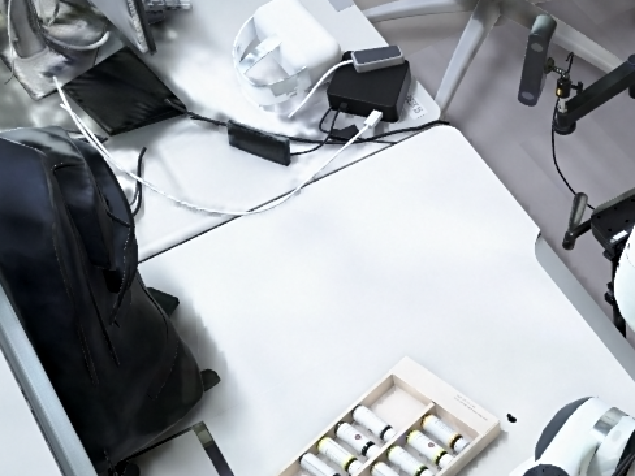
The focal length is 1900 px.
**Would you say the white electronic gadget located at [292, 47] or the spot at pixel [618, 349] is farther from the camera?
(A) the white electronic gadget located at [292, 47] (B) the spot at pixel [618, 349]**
(A)

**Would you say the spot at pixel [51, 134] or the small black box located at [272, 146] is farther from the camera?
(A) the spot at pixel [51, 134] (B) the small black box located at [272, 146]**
(B)

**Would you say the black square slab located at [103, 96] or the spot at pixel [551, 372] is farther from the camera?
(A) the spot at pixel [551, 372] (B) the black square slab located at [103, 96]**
(B)

